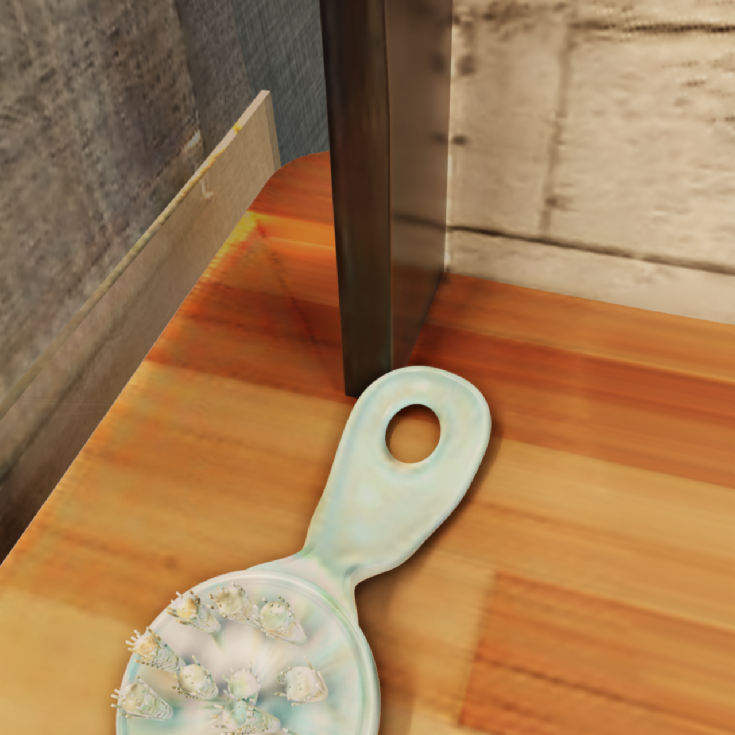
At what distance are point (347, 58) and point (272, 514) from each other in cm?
8.4

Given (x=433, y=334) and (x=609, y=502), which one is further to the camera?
(x=433, y=334)

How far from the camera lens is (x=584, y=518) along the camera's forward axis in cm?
16.2

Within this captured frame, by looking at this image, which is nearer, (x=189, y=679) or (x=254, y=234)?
(x=189, y=679)

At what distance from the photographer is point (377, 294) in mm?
165

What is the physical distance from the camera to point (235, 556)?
16.0cm

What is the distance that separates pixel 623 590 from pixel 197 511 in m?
0.080

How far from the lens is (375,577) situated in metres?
0.155

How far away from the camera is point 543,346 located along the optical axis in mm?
194

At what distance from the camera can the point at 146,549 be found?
6.38 inches

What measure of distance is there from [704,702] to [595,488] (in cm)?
4.3

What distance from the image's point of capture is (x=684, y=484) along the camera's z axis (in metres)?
0.166

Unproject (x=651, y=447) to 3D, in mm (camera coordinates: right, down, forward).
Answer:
(57, 16, 173)

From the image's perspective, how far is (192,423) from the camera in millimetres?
183

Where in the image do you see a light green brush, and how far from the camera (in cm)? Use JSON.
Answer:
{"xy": [212, 648], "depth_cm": 13.3}

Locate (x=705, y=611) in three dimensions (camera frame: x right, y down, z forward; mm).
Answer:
(58, 42, 148)

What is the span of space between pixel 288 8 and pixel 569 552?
0.253 m

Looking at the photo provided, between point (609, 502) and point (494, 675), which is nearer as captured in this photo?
point (494, 675)
